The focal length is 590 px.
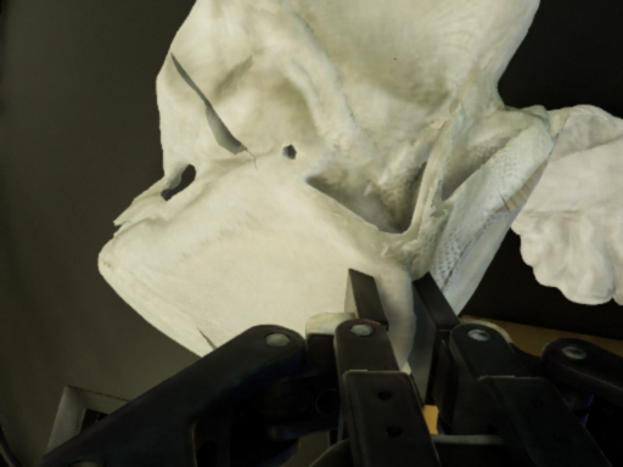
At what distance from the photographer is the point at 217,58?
165 mm

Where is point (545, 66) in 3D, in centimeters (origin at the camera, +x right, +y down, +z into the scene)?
(14.9, -10.6, 37.5)

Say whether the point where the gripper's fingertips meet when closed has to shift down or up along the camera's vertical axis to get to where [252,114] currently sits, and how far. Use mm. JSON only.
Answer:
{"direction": "up", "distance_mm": 53}

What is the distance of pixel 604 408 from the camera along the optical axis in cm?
12.4

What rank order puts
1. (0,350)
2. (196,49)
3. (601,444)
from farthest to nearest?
(0,350) > (196,49) > (601,444)

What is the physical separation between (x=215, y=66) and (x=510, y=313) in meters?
0.365

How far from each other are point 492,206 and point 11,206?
13.60 inches

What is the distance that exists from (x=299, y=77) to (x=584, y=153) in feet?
0.827

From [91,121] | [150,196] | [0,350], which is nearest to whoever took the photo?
[150,196]

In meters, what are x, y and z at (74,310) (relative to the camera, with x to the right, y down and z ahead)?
(-0.181, 0.059, 0.451)

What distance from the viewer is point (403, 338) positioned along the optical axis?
0.150 metres

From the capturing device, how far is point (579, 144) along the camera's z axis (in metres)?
0.354

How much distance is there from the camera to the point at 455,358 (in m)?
0.125

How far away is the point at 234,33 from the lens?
6.37 inches

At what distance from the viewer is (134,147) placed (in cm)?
39.2

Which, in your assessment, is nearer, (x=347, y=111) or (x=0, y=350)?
(x=347, y=111)

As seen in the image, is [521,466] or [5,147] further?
[5,147]

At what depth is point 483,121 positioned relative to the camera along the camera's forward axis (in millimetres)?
188

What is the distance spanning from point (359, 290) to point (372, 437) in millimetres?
66

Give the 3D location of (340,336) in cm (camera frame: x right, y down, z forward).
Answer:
(0.6, 2.2, 12.4)

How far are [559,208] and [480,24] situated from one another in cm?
21.3

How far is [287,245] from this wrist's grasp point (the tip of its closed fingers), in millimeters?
33

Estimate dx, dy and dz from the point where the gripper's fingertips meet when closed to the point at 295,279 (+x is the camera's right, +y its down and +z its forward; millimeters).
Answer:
(-26, -5, 5)

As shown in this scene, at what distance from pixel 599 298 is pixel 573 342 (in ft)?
0.853

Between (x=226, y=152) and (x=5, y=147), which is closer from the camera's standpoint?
(x=226, y=152)

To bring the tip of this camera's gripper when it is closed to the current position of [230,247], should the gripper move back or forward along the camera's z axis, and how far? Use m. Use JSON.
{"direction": "forward", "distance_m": 0.019}

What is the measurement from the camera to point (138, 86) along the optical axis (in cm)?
37.4
